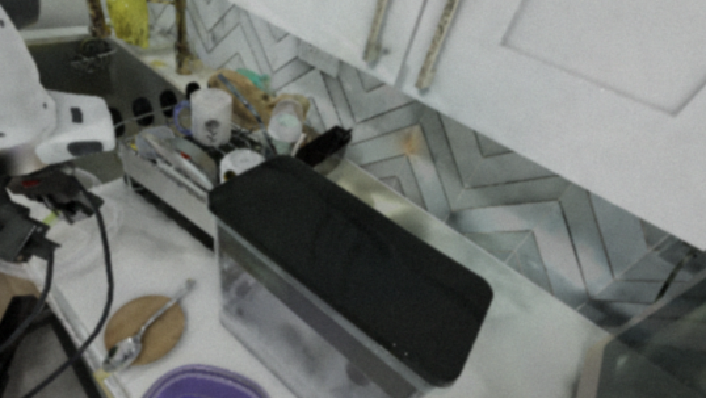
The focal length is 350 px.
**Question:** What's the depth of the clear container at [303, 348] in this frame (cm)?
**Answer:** 39.5cm.

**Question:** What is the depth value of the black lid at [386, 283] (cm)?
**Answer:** 33.4cm.

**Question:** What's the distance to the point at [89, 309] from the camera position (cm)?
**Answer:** 48.9cm.

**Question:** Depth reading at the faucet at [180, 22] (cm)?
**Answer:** 94.1cm.

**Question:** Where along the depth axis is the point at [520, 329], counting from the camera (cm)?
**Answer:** 67.0cm.

